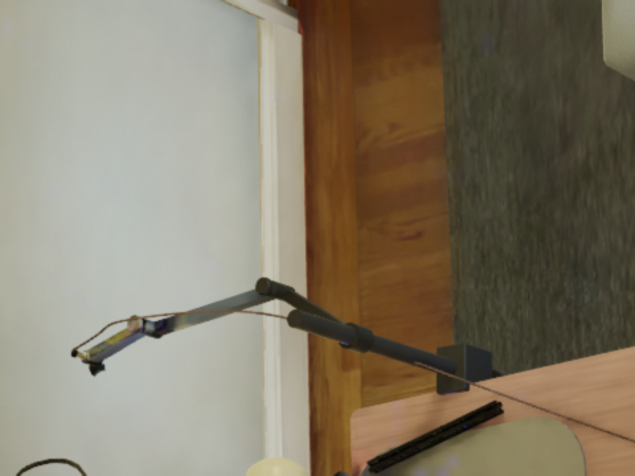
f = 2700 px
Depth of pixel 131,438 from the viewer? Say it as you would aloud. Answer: Seventeen feet.
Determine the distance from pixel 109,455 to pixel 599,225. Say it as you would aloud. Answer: Three feet.
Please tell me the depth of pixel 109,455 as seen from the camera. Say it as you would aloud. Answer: Seventeen feet.
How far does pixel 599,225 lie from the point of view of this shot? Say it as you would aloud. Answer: Seventeen feet.
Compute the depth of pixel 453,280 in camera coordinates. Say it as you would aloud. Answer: Eighteen feet.
